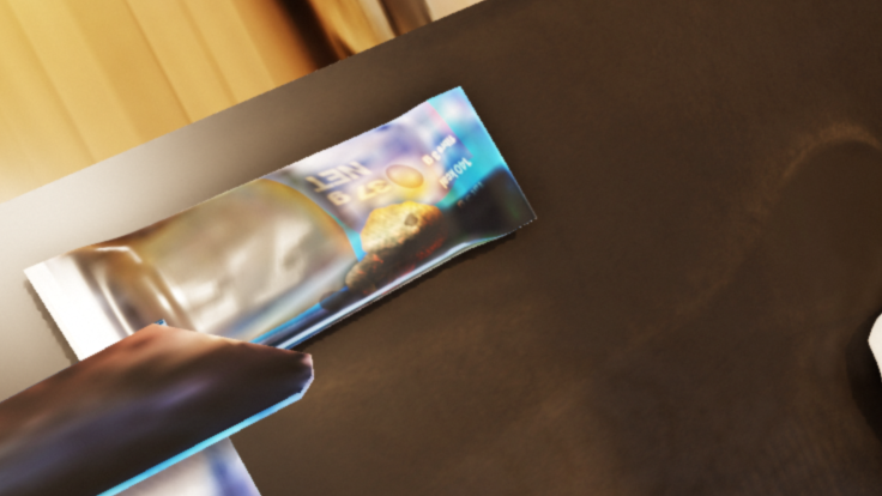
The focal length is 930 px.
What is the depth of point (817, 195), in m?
0.351
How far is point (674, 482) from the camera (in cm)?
31.0
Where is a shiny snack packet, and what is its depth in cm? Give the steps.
Pixel: (275, 268)
Edges: (70, 345), (505, 162)
Size in the image = √((505 - 70)² + (345 - 162)²) = 472 px
True size ≈ 13.3 cm
Distance = focal length · true size / size in the image = 930 · 13.3 / 472 = 26.2 cm
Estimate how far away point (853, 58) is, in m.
0.367
